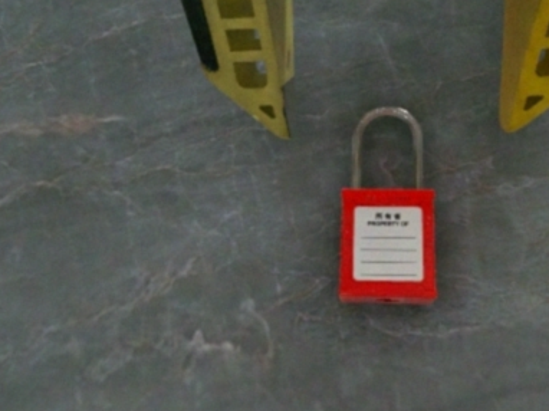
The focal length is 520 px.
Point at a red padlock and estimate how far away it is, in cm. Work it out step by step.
Pixel: (404, 257)
Edge pixels: (342, 205), (432, 205)
Size in the image = 432 - 342 = 90 px
True size ≈ 3.6 cm
Distance from the camera = focal length · true size / size in the image = 520 · 3.6 / 90 = 20.8 cm
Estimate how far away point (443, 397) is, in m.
0.209
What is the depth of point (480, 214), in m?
0.228
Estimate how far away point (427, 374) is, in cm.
21.2
